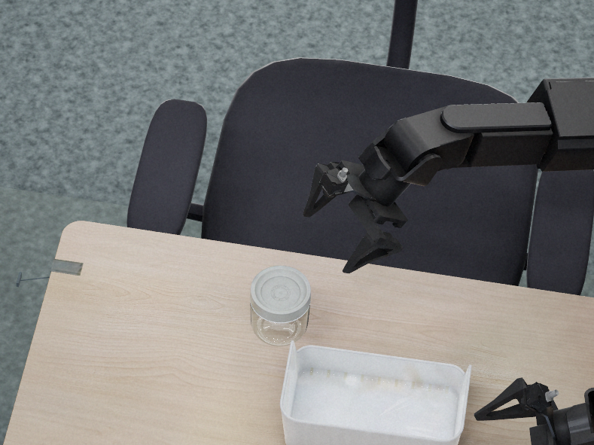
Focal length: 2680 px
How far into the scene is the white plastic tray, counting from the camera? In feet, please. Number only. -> 11.4
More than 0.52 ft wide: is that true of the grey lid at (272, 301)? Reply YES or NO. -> NO
